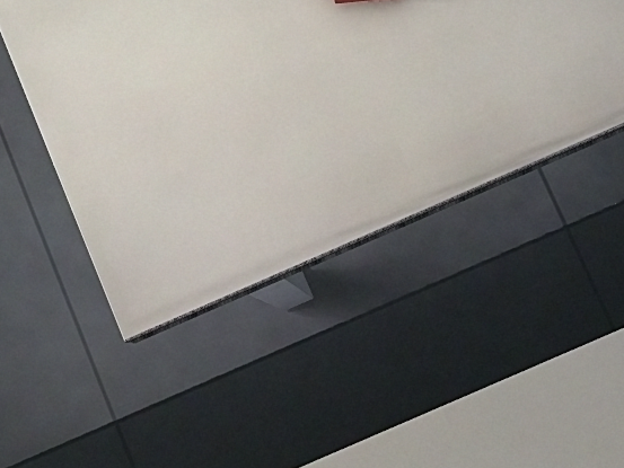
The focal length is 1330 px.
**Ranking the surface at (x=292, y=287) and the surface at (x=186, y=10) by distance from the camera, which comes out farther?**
surface at (x=292, y=287)

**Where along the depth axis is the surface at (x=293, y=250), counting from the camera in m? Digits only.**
0.891

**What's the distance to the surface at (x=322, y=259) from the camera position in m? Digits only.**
0.899

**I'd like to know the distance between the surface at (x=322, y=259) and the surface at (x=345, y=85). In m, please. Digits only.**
0.119

